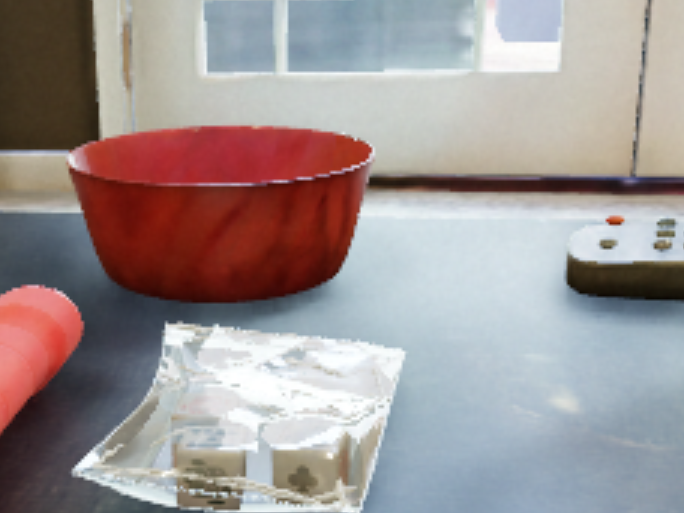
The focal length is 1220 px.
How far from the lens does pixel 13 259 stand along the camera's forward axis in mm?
504

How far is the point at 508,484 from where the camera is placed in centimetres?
31.4

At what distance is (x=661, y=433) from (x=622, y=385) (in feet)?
0.112

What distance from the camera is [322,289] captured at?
1.529 ft

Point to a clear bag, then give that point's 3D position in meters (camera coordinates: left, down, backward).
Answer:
[187,451], at (0.037, 0.047, -0.287)

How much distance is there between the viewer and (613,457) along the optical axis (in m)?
0.331

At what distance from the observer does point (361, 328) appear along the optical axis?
425 millimetres

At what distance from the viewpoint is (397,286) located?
47.0 centimetres

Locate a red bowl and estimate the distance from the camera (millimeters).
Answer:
(280,220), 426 millimeters

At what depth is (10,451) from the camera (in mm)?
326

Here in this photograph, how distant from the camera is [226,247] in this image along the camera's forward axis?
1.394ft

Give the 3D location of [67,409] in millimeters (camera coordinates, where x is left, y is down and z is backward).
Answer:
(81, 45, -354)

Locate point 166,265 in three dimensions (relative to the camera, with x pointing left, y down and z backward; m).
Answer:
(0.062, 0.003, -0.431)

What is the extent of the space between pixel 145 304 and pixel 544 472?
182 millimetres
